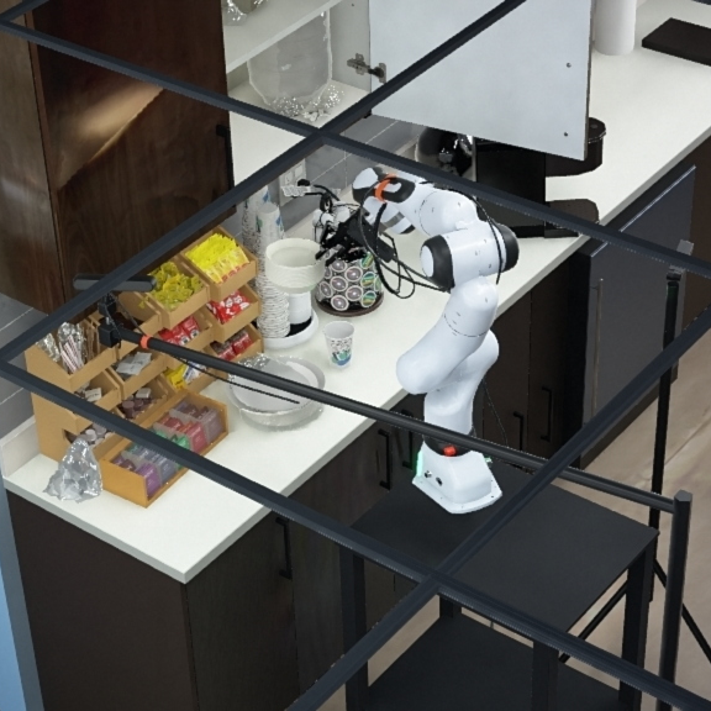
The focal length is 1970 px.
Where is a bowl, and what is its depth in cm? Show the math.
Location: (293, 261)
Edges: (265, 266), (324, 266)
Span in pixels = 324 - 265 = 59 px
True span: about 14.4 cm
Distance = focal length * true span / span in pixels = 1970 * 14.4 / 59 = 480.8 cm
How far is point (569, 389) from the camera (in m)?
5.973
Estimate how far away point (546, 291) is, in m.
5.657
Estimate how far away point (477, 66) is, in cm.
485.6
